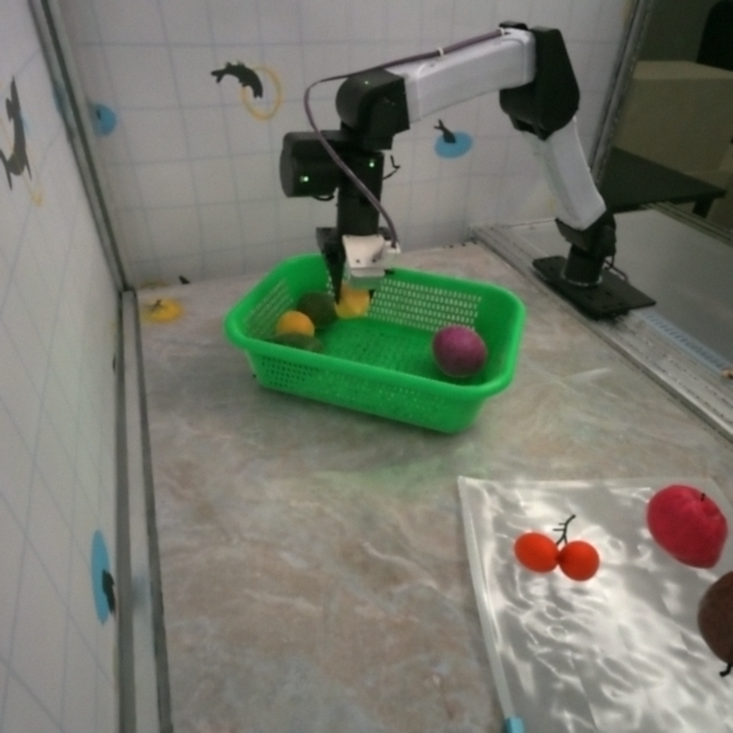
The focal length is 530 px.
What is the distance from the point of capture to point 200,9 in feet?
2.628

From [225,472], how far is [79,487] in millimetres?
170

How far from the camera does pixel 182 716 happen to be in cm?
42.1

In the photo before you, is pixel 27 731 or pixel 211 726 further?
pixel 211 726

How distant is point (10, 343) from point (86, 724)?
0.271m

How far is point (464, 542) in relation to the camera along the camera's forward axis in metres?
0.553

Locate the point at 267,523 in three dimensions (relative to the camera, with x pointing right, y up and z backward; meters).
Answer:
(-0.105, -0.166, -0.565)

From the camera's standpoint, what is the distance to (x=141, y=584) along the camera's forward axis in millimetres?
521

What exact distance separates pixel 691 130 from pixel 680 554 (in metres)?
2.037

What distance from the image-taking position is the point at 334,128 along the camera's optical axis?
3.194ft

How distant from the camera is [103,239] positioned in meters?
0.909

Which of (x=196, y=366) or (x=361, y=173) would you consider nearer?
(x=361, y=173)

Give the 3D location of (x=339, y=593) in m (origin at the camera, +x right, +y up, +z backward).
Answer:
(-0.026, -0.215, -0.505)

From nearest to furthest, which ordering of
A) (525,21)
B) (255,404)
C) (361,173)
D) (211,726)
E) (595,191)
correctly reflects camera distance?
1. (211,726)
2. (361,173)
3. (255,404)
4. (595,191)
5. (525,21)

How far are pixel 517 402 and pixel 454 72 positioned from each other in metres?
0.421

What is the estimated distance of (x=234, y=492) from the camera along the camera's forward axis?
23.44 inches

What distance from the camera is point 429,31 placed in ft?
3.065
